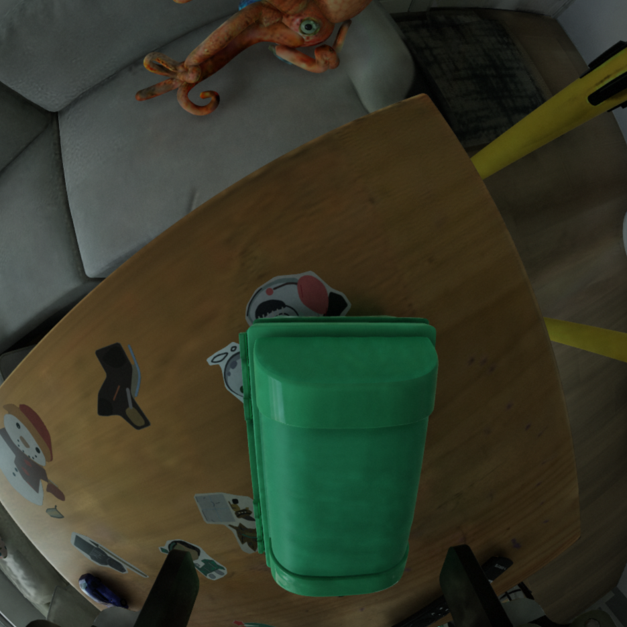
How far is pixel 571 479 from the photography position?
0.217 meters

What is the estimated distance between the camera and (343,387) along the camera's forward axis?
96 mm

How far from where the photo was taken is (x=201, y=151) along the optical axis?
0.675 meters

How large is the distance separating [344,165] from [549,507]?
14.15 inches

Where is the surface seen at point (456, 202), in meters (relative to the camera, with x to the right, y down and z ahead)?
(0.095, -0.074, 0.191)

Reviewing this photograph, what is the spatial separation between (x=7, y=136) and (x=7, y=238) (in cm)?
32.8

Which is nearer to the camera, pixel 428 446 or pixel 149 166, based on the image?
pixel 428 446

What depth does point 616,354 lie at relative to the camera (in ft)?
1.531

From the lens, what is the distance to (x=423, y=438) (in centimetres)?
10.7

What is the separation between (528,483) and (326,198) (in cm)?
28.9

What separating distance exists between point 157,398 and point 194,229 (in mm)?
118

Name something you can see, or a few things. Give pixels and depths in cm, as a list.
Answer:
- black remote control (419,617): 21.4 cm

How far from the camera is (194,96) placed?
0.657 meters

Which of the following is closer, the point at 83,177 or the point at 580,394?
the point at 83,177

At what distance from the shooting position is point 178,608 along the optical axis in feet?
0.196

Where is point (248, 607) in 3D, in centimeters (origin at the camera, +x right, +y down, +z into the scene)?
(-6.5, 29.6, 22.5)

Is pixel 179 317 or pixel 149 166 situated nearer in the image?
pixel 179 317

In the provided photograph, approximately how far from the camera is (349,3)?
46.2 centimetres
